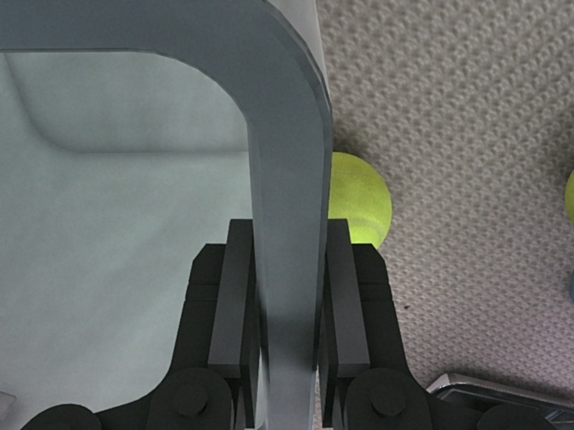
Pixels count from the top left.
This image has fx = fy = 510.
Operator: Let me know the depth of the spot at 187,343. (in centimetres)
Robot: 8.9
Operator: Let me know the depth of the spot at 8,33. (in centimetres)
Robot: 5.6
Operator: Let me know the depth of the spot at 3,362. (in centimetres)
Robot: 16.7
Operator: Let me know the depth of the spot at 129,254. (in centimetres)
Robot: 20.3
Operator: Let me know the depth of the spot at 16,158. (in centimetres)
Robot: 22.7
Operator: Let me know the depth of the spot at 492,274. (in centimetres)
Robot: 38.5
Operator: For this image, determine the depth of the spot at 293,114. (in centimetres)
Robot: 6.4
